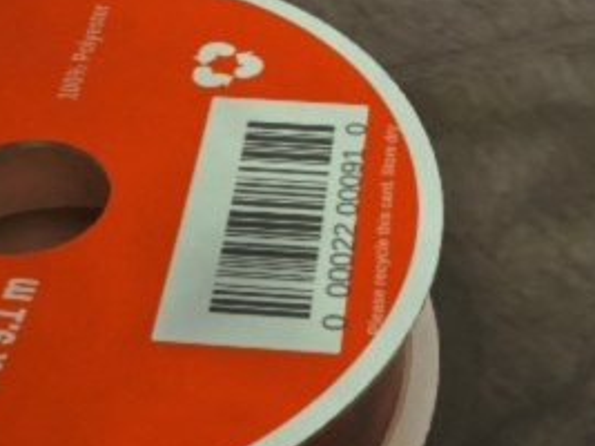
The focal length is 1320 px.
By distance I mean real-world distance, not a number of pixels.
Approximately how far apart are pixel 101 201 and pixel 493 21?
8.1 cm

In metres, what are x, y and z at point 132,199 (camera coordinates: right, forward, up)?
(-0.019, 0.158, 0.003)

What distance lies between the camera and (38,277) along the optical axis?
0.15 meters

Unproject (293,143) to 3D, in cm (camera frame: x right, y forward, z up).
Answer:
(0.0, 16.5, 1.0)

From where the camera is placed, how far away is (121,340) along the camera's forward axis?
14.2cm

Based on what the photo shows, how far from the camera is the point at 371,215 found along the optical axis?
156 millimetres

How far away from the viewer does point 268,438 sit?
132 mm

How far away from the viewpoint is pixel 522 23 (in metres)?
0.23

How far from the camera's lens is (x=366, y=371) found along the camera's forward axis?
0.14 meters

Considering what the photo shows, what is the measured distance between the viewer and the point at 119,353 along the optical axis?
0.14 m

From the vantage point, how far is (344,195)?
0.16 m

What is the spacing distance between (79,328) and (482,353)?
0.189 ft
